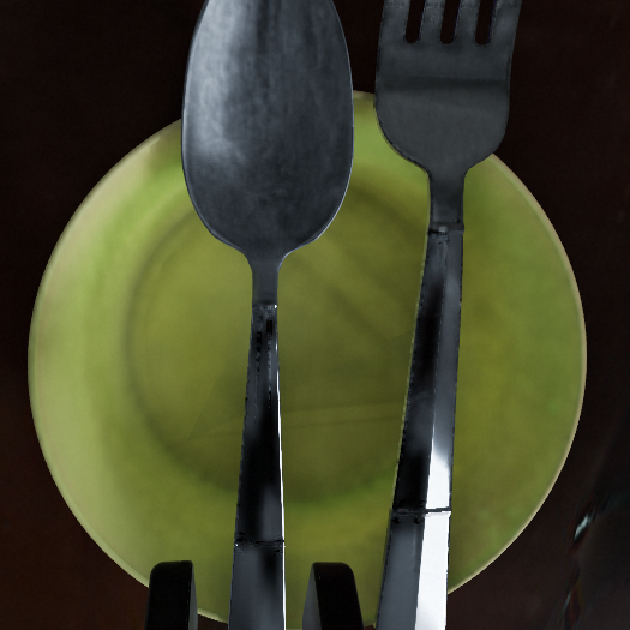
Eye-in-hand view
the spot at (180,545) vs the silver spoon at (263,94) closer to fingers - the spot at (180,545)
L/R offset from the fingertips to the silver fork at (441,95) - right by 3.8 centimeters
the silver fork depth value - 13.0 centimeters
L/R of the spot at (323,276) w.r.t. gripper - right
